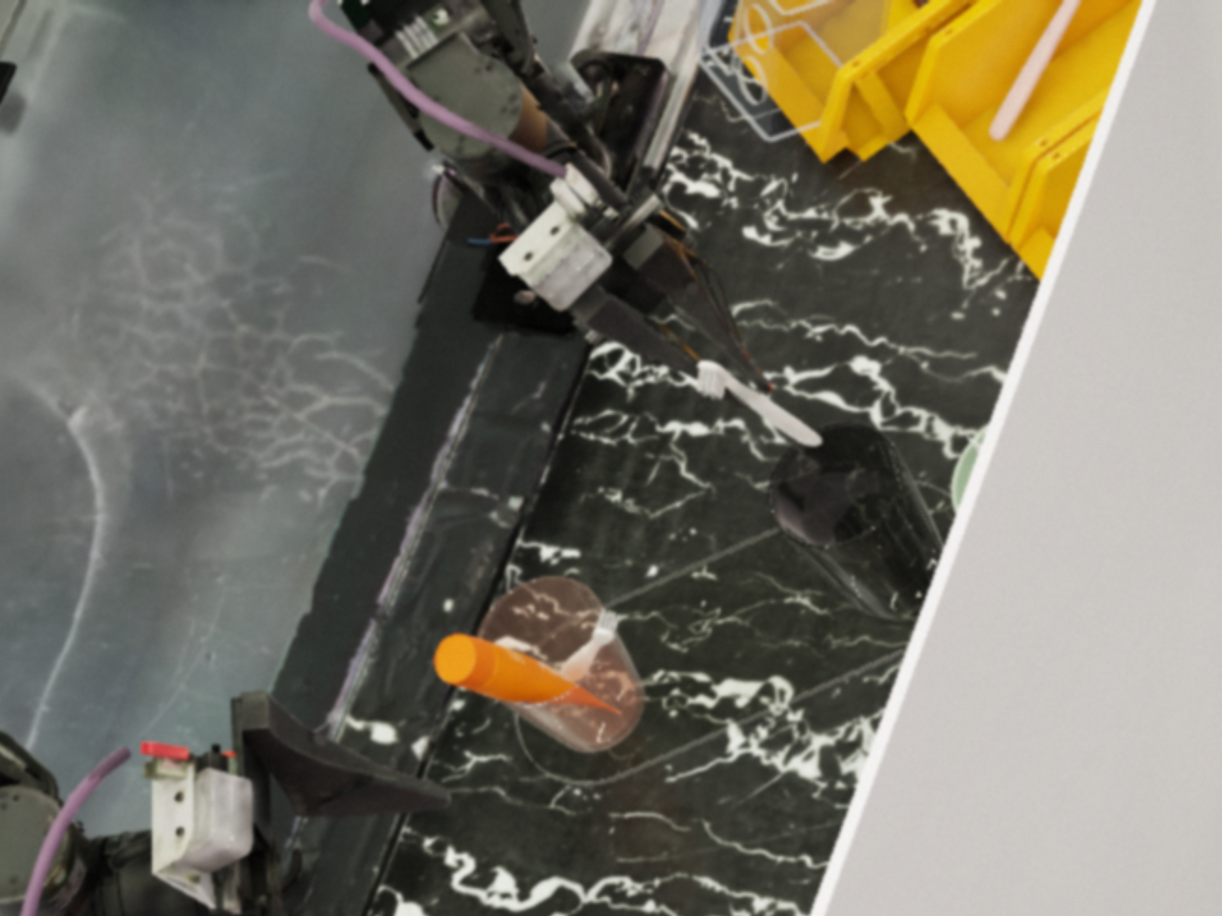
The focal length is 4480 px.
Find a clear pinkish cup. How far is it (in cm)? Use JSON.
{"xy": [612, 672], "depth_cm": 259.2}
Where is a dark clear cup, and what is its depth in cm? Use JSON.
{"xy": [841, 511], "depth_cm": 260.0}
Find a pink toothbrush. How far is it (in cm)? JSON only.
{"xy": [1023, 91], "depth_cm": 273.1}
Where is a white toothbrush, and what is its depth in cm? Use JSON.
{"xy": [800, 432], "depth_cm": 249.9}
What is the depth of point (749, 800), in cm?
260.6
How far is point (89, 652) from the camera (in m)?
2.840
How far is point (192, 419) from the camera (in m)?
2.895
